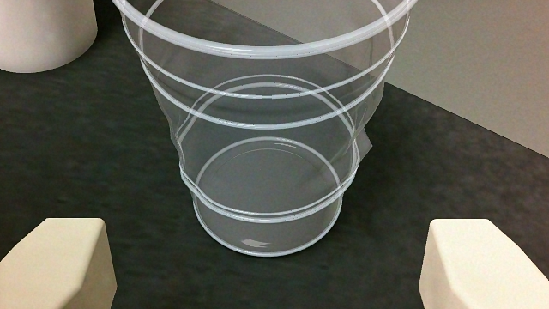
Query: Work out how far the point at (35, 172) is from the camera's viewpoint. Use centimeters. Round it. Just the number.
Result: 27
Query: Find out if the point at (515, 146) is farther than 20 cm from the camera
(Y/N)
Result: Y.
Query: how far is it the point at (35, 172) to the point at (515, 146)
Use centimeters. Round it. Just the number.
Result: 22
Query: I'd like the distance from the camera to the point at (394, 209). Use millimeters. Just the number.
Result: 262
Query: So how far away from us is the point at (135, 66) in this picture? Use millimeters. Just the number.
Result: 323
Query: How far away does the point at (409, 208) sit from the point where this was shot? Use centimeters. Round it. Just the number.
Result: 26
